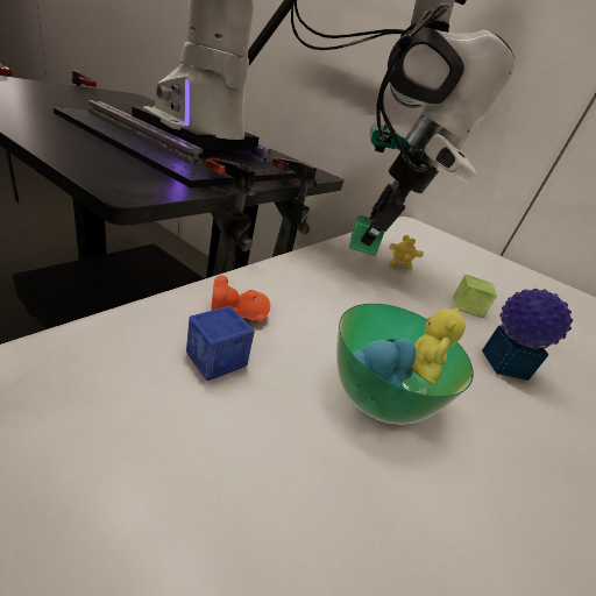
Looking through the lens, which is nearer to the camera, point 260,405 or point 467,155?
point 260,405

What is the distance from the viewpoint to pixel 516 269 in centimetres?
97.2

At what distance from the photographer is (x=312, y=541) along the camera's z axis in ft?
0.918

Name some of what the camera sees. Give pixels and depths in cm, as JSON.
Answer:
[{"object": "orange toy", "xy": [221, 291], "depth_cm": 45.7}, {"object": "dark blue block", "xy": [504, 363], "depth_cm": 51.9}, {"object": "purple ball", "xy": [534, 324], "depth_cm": 47.2}, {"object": "yellow spiky toy", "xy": [404, 254], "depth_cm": 75.9}, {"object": "light green block", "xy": [470, 289], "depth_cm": 65.5}]

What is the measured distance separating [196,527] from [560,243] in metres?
1.082

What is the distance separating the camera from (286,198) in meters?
0.724

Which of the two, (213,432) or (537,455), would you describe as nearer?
(213,432)

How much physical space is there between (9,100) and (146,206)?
594 millimetres

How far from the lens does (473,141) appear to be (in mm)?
1001

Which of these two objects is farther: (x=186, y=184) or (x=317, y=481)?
(x=186, y=184)

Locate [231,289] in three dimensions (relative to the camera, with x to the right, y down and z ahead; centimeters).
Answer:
(-9.1, -1.2, 48.2)

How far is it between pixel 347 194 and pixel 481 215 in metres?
0.455

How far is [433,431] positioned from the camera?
407 millimetres

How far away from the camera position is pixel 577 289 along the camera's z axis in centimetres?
95.5

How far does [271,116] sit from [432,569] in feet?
4.782

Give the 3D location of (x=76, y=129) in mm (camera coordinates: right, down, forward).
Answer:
(-438, -332, 702)

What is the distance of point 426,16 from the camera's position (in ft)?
1.439

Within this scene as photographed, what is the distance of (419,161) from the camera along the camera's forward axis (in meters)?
0.587
